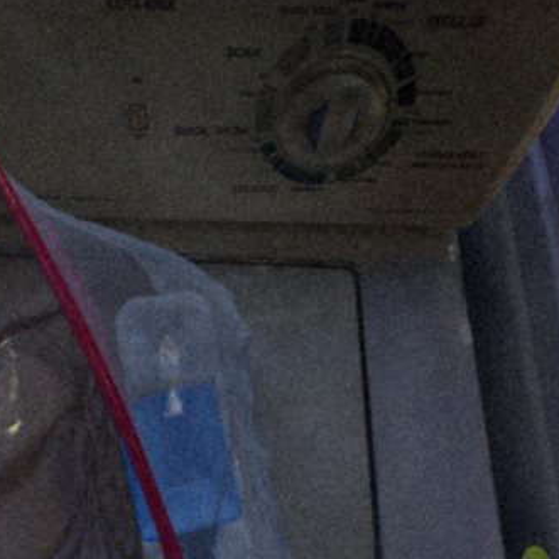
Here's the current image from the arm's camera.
Measured from the camera, the farther of the spot at x=434, y=259 and the spot at x=340, y=451 is the spot at x=434, y=259.
The spot at x=189, y=254 sits 32 centimeters from the camera.
The spot at x=314, y=293 sits 32 centimeters from the camera.
Measured from the camera, the spot at x=208, y=260 is 33 centimeters away.
